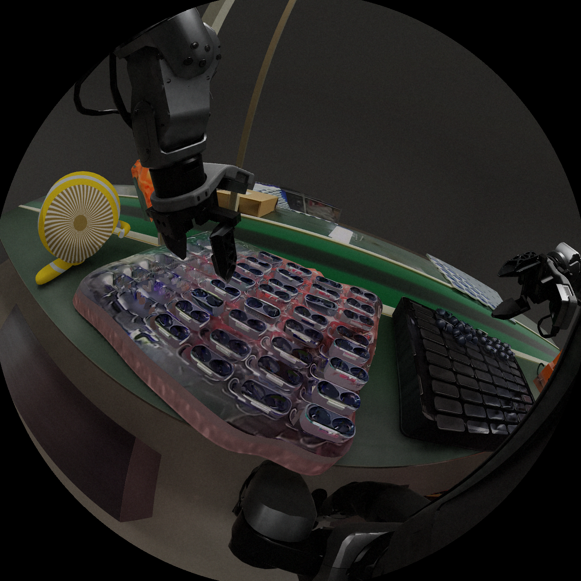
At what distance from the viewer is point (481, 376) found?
0.841ft

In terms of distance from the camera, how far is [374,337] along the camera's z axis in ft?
1.009

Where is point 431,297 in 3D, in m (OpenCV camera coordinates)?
(0.535, 0.027, 0.657)

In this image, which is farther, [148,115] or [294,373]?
[294,373]

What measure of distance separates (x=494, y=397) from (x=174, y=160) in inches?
22.56

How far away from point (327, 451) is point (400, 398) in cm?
17.6

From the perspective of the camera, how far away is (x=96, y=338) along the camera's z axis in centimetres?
21.2

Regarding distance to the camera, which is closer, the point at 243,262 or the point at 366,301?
the point at 366,301

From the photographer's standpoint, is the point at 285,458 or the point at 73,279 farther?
the point at 73,279

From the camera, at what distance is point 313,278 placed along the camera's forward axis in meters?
0.418

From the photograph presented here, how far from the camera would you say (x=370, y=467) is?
17.4cm

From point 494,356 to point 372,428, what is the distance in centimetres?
43.7

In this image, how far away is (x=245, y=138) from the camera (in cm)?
65.3

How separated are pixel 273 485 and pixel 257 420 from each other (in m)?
0.136

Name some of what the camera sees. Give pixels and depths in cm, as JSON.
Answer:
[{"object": "yellow white fan", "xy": [81, 219], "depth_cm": 26.3}]

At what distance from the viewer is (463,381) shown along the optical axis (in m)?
0.244

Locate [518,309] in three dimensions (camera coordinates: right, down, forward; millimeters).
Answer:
(326, 27, 162)

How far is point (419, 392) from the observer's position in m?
0.223
